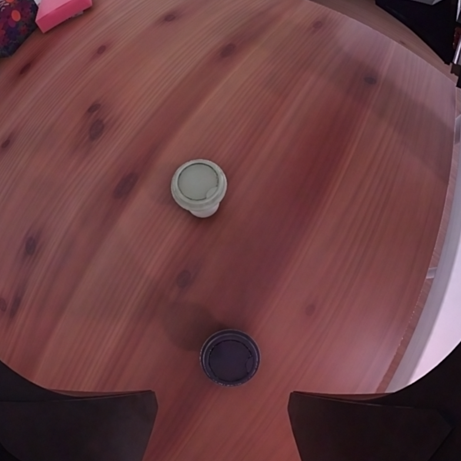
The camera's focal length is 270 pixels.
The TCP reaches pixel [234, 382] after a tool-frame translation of 0.6 centimetres right, 2.1 centimetres down and 3.5 centimetres forward.
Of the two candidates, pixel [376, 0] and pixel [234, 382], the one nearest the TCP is pixel [234, 382].
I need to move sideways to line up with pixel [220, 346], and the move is 0.2 centimetres left.
